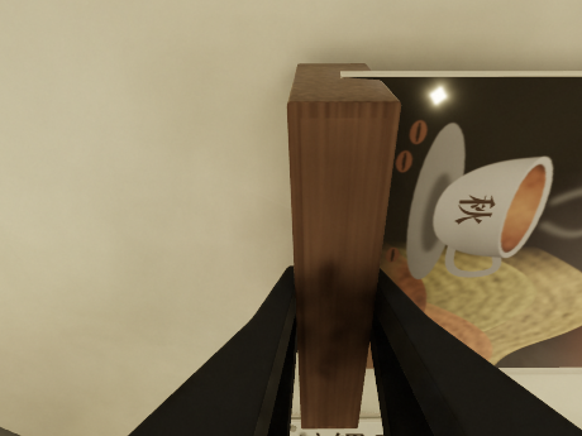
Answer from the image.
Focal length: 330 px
Prompt: Can you tell how far the spot at (319,363) is from the camera?
(A) 0.190 m (B) 0.110 m
Response: B

Prompt: Where along the depth axis is the spot at (209,315), counting from the camera?
(A) 0.127 m (B) 0.189 m
Response: B

Prompt: closer one? the spot at (380,17) / the spot at (471,351)
(A) the spot at (380,17) (B) the spot at (471,351)
Response: B

Prompt: Which is farther from the spot the photo was taken from, the spot at (74,321) or the spot at (392,427)?
(A) the spot at (74,321) (B) the spot at (392,427)
Response: A

Prompt: Find the depth of the spot at (406,39).
(A) 0.097 m (B) 0.030 m (C) 0.054 m
Response: A

